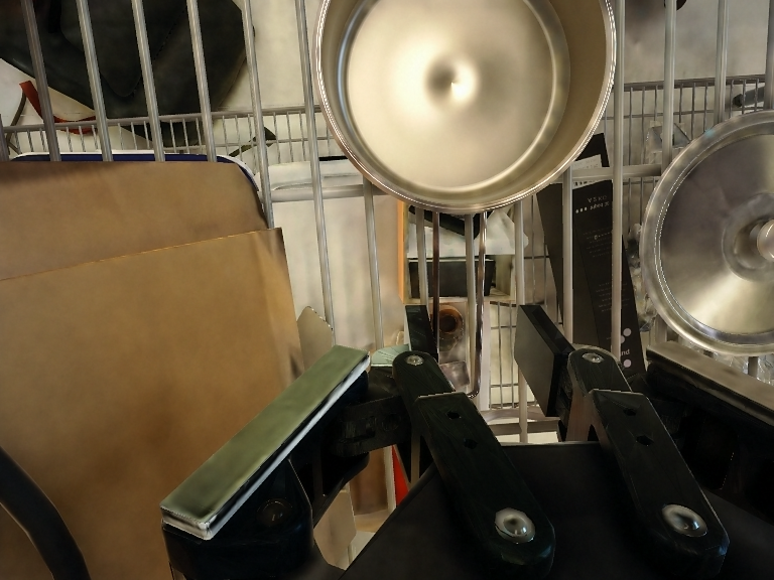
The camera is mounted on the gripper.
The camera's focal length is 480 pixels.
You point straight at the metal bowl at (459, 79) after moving 0.2 centimeters left and 8.5 centimeters up.
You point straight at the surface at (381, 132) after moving 3.1 centimeters left and 6.6 centimeters up.
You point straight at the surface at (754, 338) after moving 12.4 centimeters right and 1.6 centimeters down.
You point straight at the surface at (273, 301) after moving 7.2 centimeters left and 0.7 centimeters up.
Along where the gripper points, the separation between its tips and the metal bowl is 4.2 centimeters.
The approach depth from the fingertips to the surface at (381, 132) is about 3.8 centimeters.
